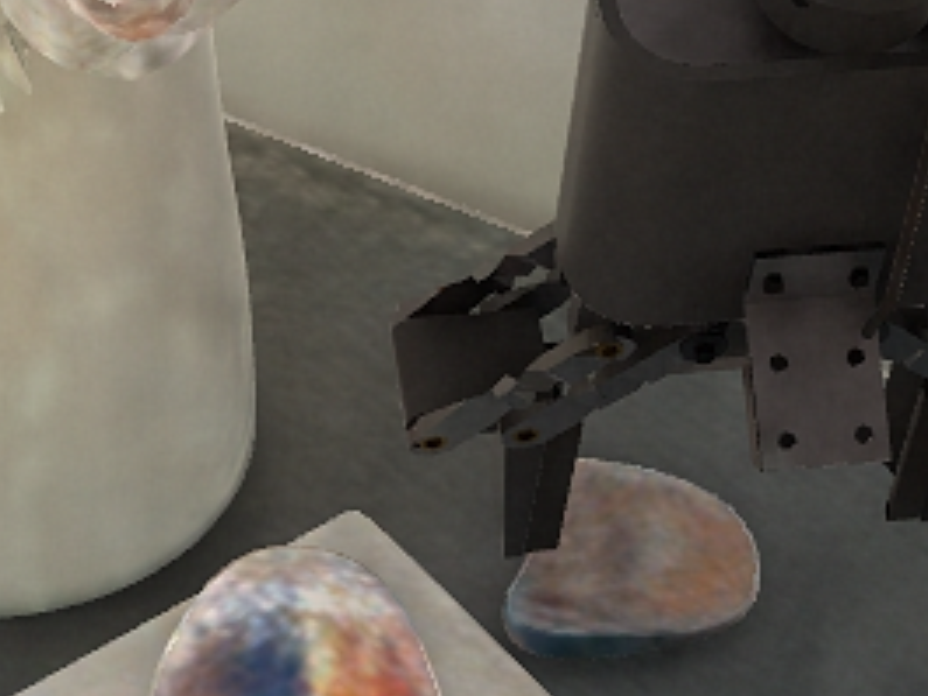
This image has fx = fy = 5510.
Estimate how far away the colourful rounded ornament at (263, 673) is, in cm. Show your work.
Real span ≈ 5.7 cm
Edge pixels: (154, 673), (433, 673)
Span in pixels = 433 − 154 = 279 px
Distance = focal length × real span / span in pixels = 5510 × 5.7 / 279 = 112.6 cm
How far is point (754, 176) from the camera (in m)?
1.089
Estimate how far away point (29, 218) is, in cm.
114.9
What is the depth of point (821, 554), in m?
1.272
